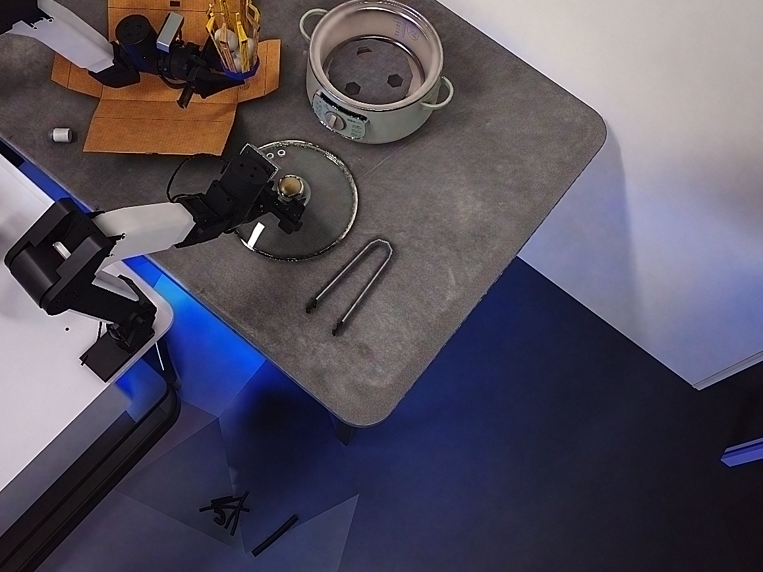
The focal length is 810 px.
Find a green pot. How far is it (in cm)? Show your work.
Pixel: (418, 29)
Opposite edges: (306, 86), (442, 53)
Apparent span = sqrt((442 - 306)**2 + (86 - 53)**2) = 140 px
Physical span ~ 25.0 cm
Depth = focal length * physical span / apparent span = 810 * 25.0 / 140 = 144.6 cm
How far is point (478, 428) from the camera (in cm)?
209.6
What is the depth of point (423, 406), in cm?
210.6
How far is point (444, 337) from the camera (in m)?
1.40
